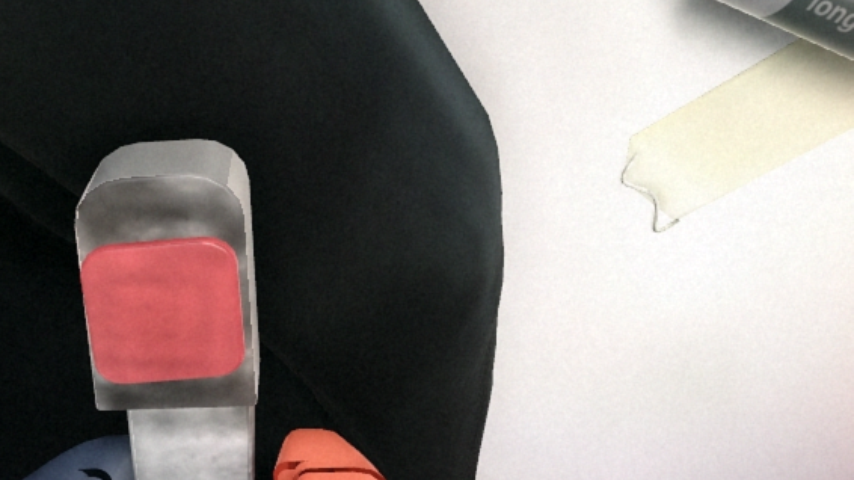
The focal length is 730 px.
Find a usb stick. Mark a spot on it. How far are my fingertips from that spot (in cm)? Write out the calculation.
Where the fingertips would meet: at (289, 438), depth ≈ 7.9 cm
Usb stick: at (147, 334), depth ≈ 6.1 cm
Forward = object depth − fingertip depth = 6.1 − 7.9 = -1.8 cm
Right of the fingertips ≈ -1.0 cm
Down from the fingertips ≈ -1.4 cm
Distance = √(forward² + right² + down²) = √((-1.8)² + (-1.0)² + (-1.4)²) = 2.5 cm
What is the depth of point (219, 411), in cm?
6.9
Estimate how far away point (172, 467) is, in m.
0.072
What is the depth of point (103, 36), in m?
0.068
